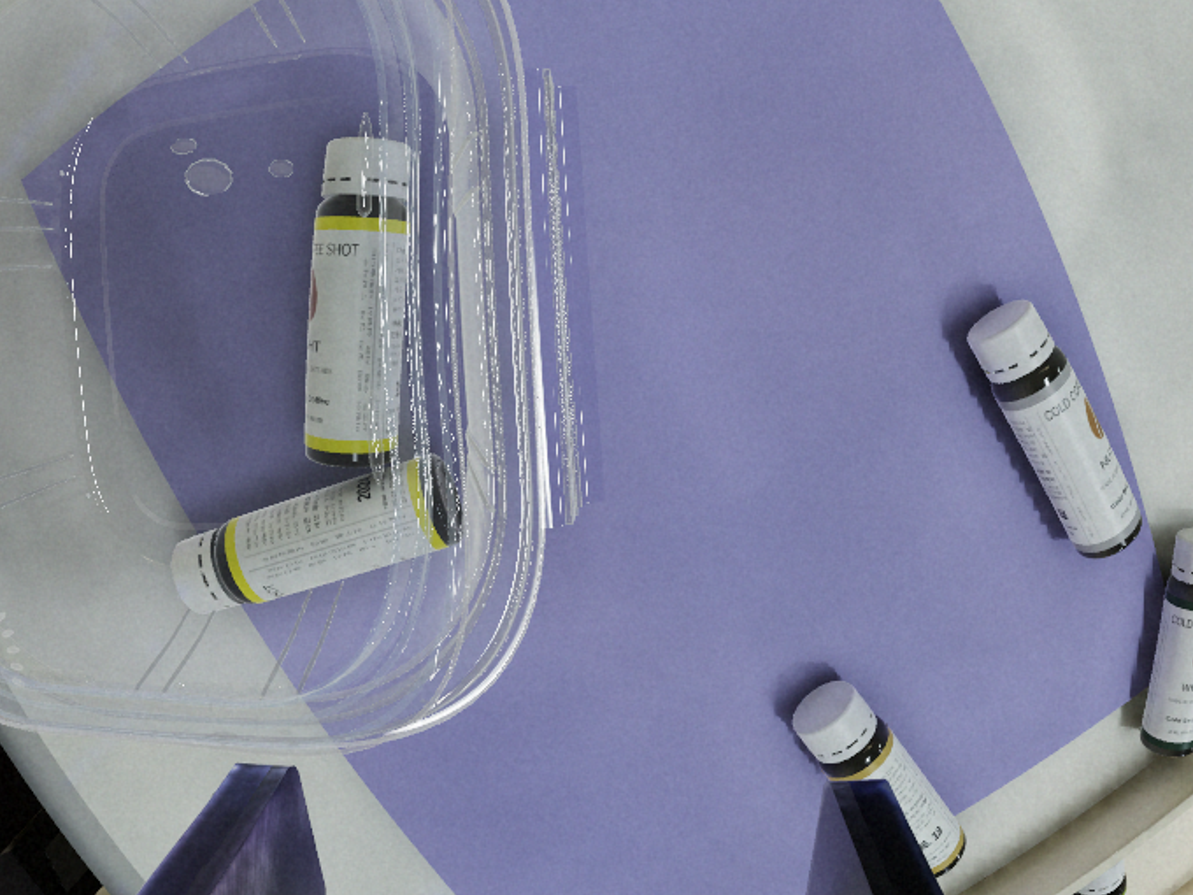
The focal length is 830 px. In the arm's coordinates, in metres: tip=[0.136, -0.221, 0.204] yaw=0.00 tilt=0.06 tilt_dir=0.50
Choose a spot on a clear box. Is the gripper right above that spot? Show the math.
Clear box: at (262, 60)
Spot straight below the gripper: (565, 518)
Error right in the picture ≈ -0.050 m
Error up in the picture ≈ 0.101 m
Picture right, in the arm's axes = (cos(yaw), sin(yaw)) = (cos(0.00), sin(0.00)) = (1.000, 0.000)
Picture up, in the arm's axes = (-sin(yaw), cos(yaw)) = (0.000, 1.000)
Move = error right × picture right + error up × picture up = -0.050 × (1.000, 0.000) + 0.101 × (0.000, 1.000) = (-0.050, 0.101) m
Goal = tip + move = (0.136, -0.221) + (-0.050, 0.101) = (0.086, -0.120) m
Length of the move = √((-0.050)² + 0.101²) = 0.113 m
Lined up (within 0.02 m)? 0.113 ≥ 0.02, so no
